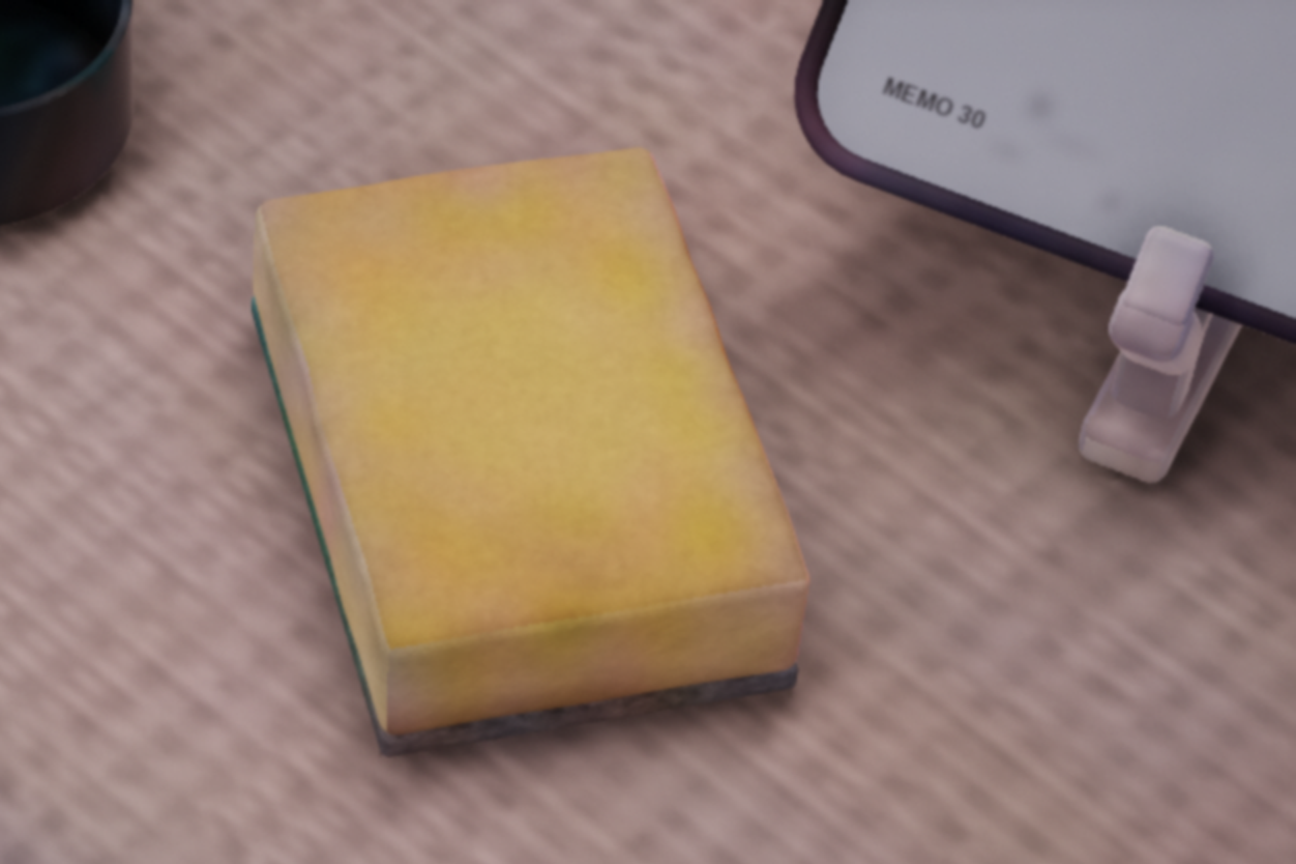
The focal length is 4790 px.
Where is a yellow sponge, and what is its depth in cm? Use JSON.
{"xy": [538, 391], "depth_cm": 78.3}
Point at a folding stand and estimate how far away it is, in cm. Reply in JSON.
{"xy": [1173, 265], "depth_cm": 77.9}
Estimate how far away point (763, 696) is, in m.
0.78
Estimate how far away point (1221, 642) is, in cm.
79.6
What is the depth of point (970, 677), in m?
0.79
